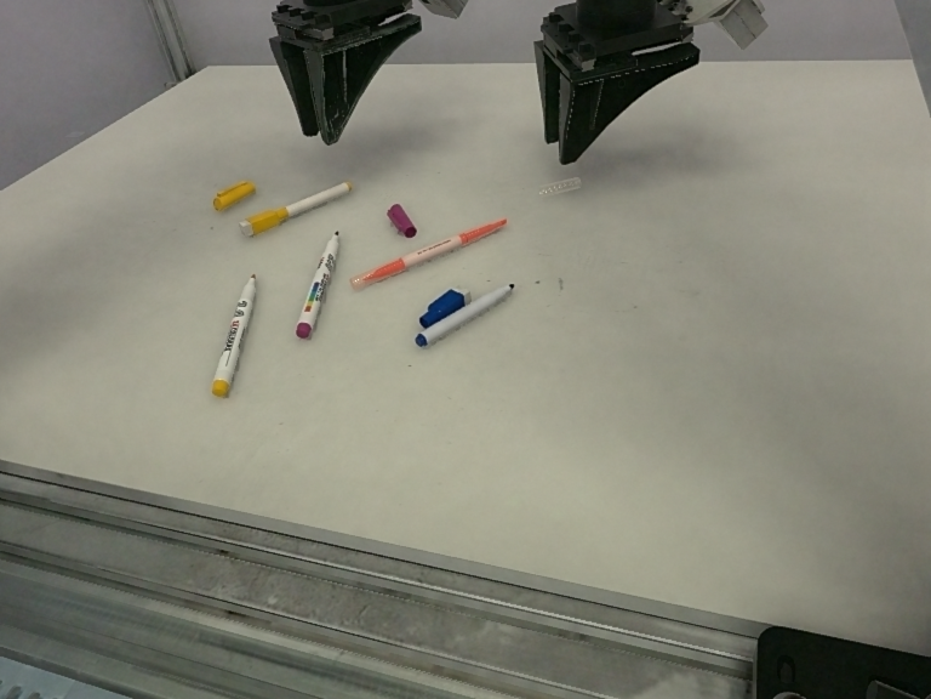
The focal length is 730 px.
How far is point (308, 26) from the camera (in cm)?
54.2
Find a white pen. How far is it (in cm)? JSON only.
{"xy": [489, 301], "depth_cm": 49.1}
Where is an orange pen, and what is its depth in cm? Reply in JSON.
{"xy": [355, 280], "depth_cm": 52.7}
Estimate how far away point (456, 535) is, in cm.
35.2
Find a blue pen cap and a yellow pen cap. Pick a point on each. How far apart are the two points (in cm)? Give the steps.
Blue pen cap: at (455, 299), depth ≈ 48.5 cm
Yellow pen cap: at (235, 194), depth ≈ 66.3 cm
Difference in the image plane ≈ 23.0 cm
Depth difference = 66.3 − 48.5 = 17.8 cm
Distance = √(difference in the image plane² + depth difference²) = √(23.0² + 17.8²) = 29.1 cm
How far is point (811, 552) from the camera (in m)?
0.32
